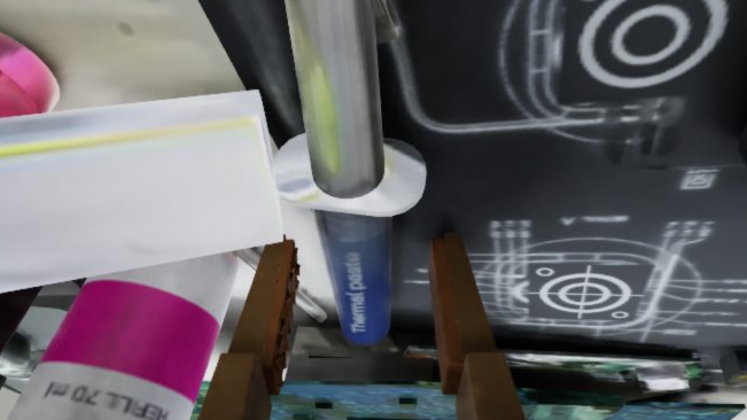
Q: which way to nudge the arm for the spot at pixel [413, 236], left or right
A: Going by the photo, right.
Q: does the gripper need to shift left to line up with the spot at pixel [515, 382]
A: No
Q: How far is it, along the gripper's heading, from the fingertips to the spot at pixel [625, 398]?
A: It's 6 millimetres.
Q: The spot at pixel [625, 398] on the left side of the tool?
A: No
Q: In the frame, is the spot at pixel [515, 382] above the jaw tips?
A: No.
